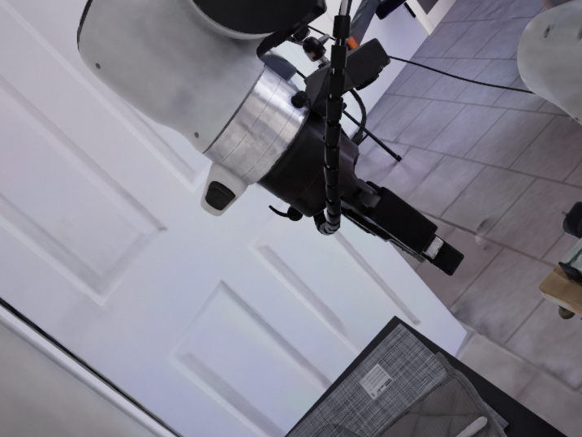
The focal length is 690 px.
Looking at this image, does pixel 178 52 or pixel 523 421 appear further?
pixel 523 421

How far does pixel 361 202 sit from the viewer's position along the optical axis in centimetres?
54.6

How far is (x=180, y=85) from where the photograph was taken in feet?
1.68

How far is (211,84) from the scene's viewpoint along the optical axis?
0.52 meters

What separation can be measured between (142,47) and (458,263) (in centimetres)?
30.3

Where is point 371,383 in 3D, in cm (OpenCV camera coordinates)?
(13.3, 27.3, 113.5)

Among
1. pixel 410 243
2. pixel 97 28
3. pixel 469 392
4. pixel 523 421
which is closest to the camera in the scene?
pixel 97 28

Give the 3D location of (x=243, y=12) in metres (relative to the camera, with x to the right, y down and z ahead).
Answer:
(-0.030, -0.130, 0.441)

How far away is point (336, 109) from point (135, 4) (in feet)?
0.60

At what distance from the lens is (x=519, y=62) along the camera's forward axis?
72.7 cm

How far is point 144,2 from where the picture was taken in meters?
0.51

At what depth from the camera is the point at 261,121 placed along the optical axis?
1.715ft

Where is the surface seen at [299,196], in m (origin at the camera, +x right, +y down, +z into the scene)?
(0.007, -0.017, 0.556)

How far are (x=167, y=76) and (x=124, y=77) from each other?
0.106 ft

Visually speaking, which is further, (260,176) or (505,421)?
(505,421)

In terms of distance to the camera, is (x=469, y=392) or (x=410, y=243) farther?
(x=469, y=392)

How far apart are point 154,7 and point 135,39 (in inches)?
1.10

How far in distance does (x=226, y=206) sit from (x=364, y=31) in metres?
0.59

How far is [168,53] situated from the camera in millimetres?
505

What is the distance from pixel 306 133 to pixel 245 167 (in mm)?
54

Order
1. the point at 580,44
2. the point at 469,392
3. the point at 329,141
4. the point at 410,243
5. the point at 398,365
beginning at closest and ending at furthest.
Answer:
the point at 329,141, the point at 410,243, the point at 580,44, the point at 469,392, the point at 398,365

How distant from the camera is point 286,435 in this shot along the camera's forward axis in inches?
46.96

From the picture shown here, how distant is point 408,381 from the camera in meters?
1.08
